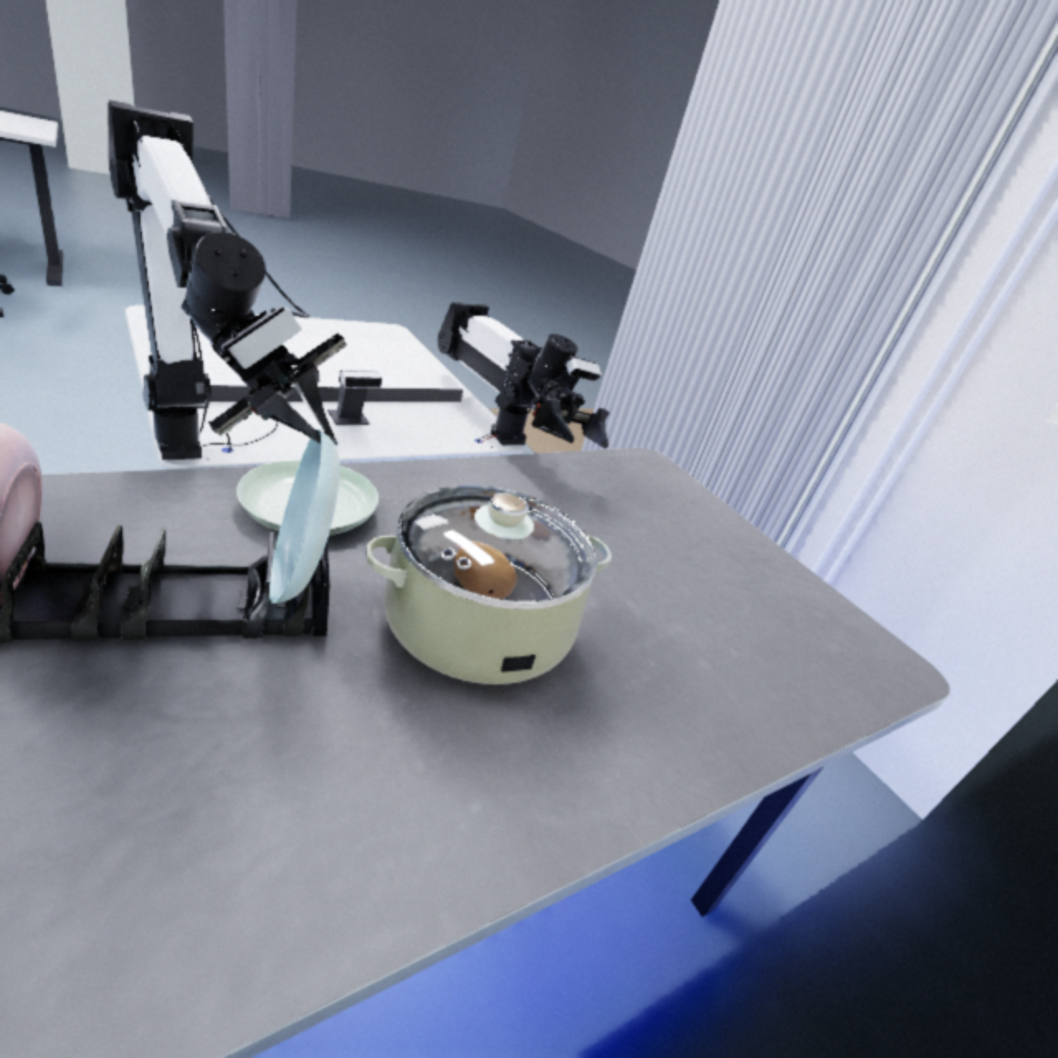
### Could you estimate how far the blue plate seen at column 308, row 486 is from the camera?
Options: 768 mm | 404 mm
768 mm

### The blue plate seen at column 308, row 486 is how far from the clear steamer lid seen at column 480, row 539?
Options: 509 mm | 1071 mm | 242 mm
242 mm

